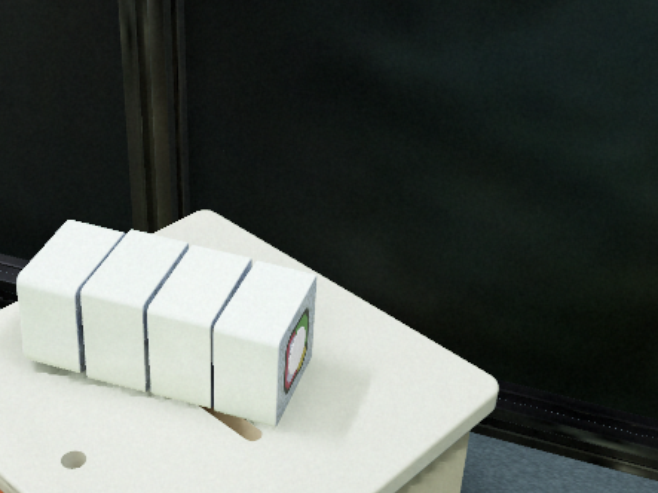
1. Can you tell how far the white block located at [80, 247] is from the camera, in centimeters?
About 35.7 centimetres
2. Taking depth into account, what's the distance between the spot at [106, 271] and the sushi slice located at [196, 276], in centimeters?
About 2.8 centimetres
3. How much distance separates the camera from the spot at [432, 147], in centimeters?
About 45.6 centimetres
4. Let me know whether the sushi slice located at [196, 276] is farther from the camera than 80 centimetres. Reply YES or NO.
NO
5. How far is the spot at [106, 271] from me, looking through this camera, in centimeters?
About 34.7 centimetres
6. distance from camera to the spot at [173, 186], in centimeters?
About 48.0 centimetres
